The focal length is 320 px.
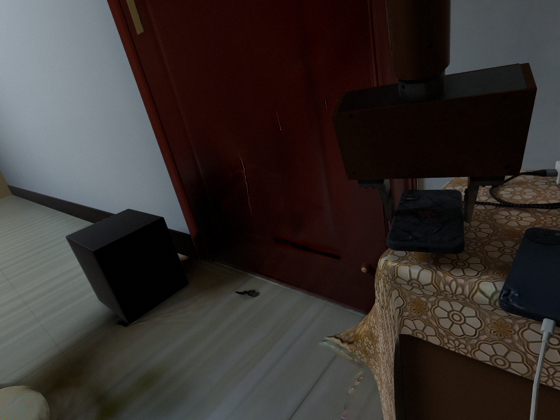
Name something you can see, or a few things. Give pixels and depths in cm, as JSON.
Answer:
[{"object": "black braided cable", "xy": [534, 206], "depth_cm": 39.6}, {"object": "phone cable plug", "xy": [547, 322], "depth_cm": 24.7}, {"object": "black box", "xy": [127, 239], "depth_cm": 109.5}, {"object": "white cable", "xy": [543, 348], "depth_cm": 23.1}, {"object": "black phone", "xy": [418, 214], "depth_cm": 38.1}]

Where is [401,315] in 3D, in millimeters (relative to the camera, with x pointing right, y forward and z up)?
(144, 380, -126)

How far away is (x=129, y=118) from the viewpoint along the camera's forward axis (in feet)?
4.362

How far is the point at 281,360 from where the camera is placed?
34.03 inches

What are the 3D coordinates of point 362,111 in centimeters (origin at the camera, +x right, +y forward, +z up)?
(7.4, 28.9, 8.9)

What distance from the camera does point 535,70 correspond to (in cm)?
48.3

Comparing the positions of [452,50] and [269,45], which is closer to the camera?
[452,50]

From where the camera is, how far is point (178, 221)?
1.451m

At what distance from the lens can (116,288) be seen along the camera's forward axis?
1.086 meters

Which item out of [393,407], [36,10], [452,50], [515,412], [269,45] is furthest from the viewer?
[36,10]

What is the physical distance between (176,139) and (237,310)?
2.145 feet

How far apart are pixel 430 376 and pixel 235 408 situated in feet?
1.752

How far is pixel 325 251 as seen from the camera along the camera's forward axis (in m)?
0.933

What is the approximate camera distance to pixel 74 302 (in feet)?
4.441

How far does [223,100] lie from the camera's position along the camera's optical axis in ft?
3.059

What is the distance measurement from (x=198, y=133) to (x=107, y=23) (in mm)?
532

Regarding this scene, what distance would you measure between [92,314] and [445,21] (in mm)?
1431

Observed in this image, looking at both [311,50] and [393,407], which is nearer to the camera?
[393,407]
